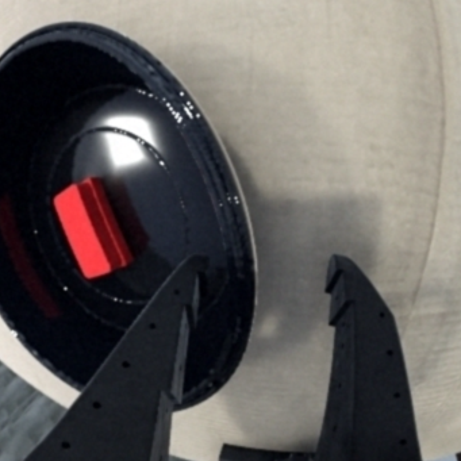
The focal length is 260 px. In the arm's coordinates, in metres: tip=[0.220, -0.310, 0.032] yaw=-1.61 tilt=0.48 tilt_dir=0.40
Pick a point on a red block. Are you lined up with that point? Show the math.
Red block: pixel (91, 241)
Spot straight below the gripper: (271, 233)
Gap right in the image ≈ -0.065 m
Gap up in the image ≈ -0.006 m
Image right, in the arm's axes = (cos(yaw), sin(yaw)) = (cos(-1.61), sin(-1.61)) = (-0.039, -0.999)
Image up, in the arm's axes = (-sin(yaw), cos(yaw)) = (0.999, -0.039)
Move = gap right × image right + gap up × image up = -0.065 × (-0.039, -0.999) + (-0.006) × (0.999, -0.039) = (-0.003, 0.065) m
Target = tip + move = (0.220, -0.310) + (-0.003, 0.065) = (0.217, -0.245) m
Distance to move = √((-0.003)² + 0.065²) = 0.065 m
Lined up (within 0.02 m)? 0.065 ≥ 0.02, so no
